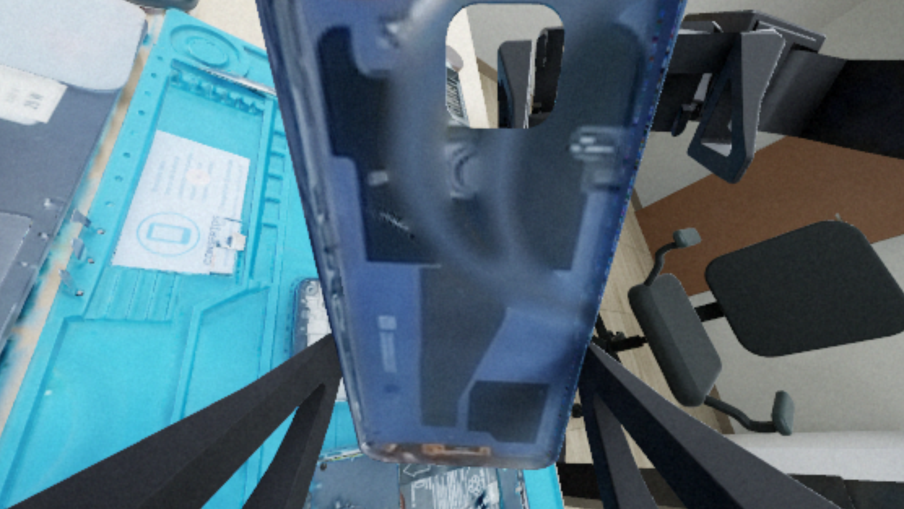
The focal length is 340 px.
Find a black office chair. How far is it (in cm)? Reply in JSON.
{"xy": [774, 290], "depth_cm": 130.0}
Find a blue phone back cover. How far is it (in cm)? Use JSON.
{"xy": [462, 217], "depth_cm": 8.4}
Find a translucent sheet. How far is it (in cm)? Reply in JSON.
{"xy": [47, 17], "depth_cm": 17.6}
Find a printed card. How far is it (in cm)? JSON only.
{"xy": [189, 205], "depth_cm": 19.1}
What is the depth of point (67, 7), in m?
0.18
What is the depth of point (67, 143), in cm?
16.1
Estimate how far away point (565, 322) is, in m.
0.10
